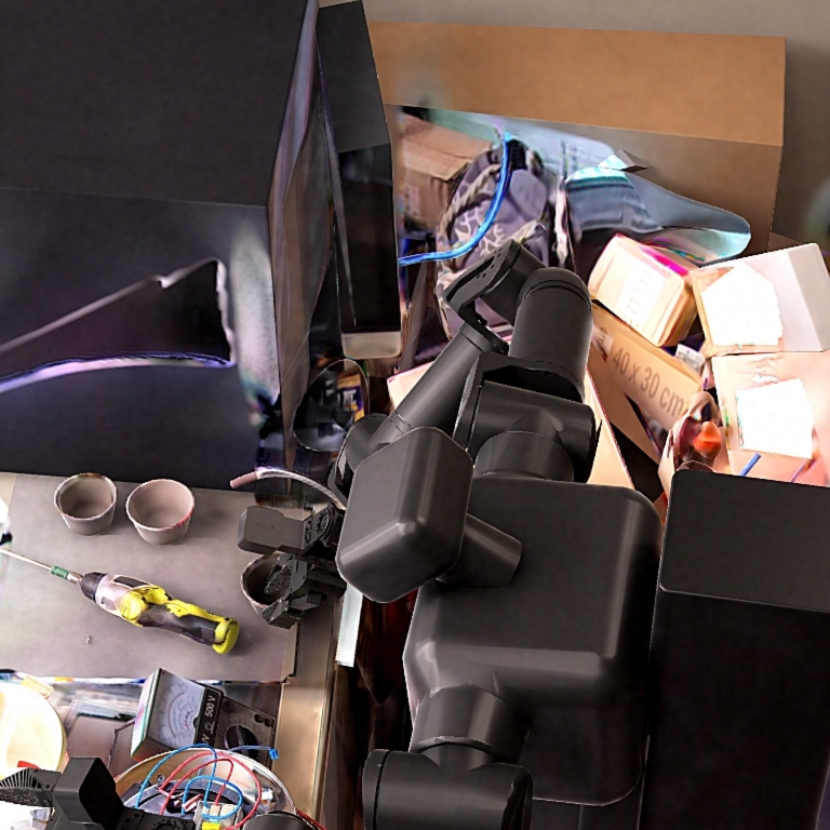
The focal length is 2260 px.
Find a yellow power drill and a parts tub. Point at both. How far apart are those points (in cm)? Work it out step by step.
Yellow power drill: at (101, 587), depth: about 285.9 cm
Parts tub: at (162, 501), depth: about 300.2 cm
Difference in the image plane: about 12.0 cm
Depth difference = 300.2 - 285.9 = 14.3 cm
Straight-line distance = sqrt(difference in the image plane^2 + depth difference^2) = sqrt(12.0^2 + 14.3^2) = 18.7 cm
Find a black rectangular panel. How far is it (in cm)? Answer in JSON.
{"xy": [371, 192], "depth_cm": 290.4}
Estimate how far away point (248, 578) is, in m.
2.88
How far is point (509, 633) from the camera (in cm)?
203.0
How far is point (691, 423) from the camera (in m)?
3.00
